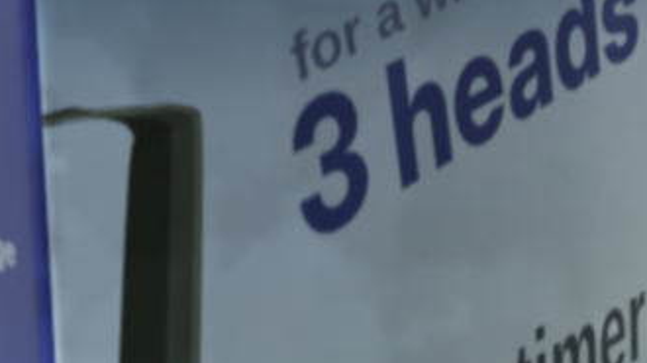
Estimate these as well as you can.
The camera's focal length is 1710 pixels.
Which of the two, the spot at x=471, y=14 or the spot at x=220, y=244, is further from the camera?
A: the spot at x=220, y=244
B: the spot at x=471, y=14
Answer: B
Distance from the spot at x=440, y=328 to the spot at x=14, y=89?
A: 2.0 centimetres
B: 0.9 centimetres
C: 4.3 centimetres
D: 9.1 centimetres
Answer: C
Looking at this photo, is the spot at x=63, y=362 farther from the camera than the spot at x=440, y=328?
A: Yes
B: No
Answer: B
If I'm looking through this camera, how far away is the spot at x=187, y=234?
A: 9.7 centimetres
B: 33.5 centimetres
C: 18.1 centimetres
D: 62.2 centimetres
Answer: A
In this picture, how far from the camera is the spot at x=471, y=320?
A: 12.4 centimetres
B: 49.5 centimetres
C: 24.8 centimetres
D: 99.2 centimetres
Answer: A
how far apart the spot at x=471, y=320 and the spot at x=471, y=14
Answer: 2.2 centimetres.
